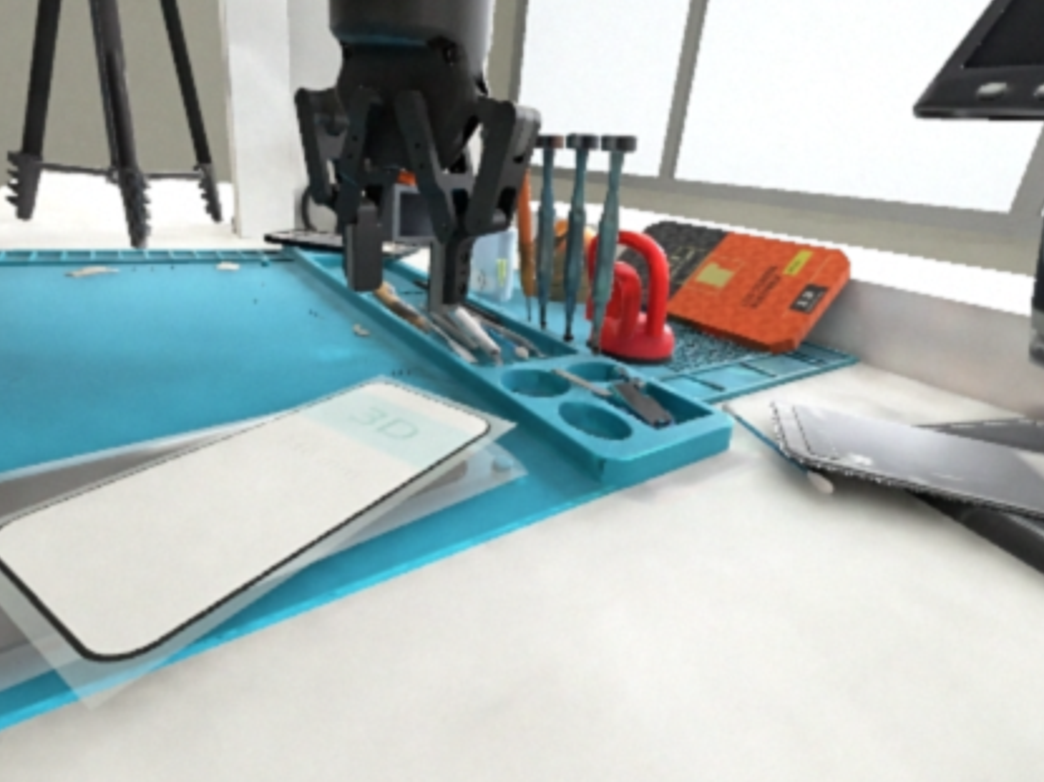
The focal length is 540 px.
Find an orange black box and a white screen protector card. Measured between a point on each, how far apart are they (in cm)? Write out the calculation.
Orange black box: pixel (763, 318), depth: about 39.9 cm
White screen protector card: pixel (111, 597), depth: about 12.2 cm
Difference in the image plane: about 29.0 cm
Depth difference = 39.9 - 12.2 = 27.7 cm
Straight-line distance = sqrt(difference in the image plane^2 + depth difference^2) = sqrt(29.0^2 + 27.7^2) = 40.1 cm
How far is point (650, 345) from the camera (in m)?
0.34
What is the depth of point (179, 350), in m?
0.29
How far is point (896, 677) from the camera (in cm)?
13.9
